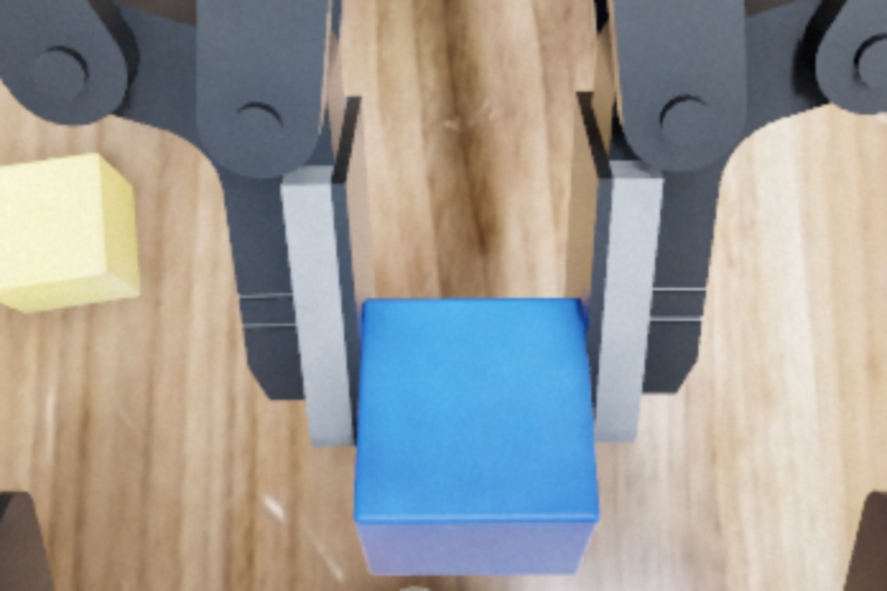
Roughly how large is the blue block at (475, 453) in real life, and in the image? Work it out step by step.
Actual size ~ 3.3 cm
Edge pixels: (475, 298), (475, 575)
Size in pixels = 575 - 298 = 277 px
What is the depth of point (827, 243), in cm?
24.5
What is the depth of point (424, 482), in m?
0.112
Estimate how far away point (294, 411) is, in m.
0.235
